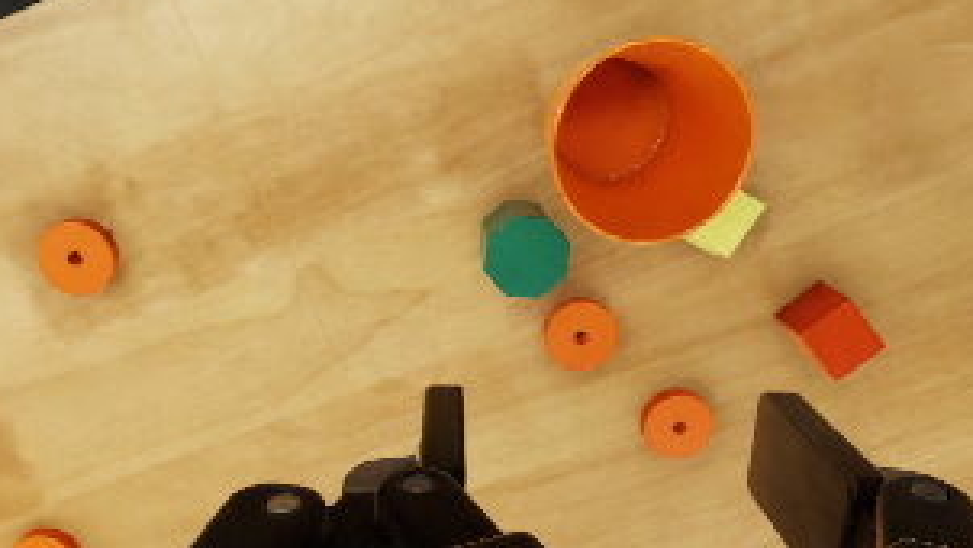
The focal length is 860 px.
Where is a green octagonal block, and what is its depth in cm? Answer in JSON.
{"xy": [533, 269], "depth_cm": 38.5}
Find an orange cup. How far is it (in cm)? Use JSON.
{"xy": [671, 143], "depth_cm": 38.9}
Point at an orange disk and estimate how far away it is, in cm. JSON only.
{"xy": [658, 414], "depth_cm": 44.1}
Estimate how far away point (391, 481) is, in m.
0.121
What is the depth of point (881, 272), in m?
0.426
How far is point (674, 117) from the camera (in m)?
0.388
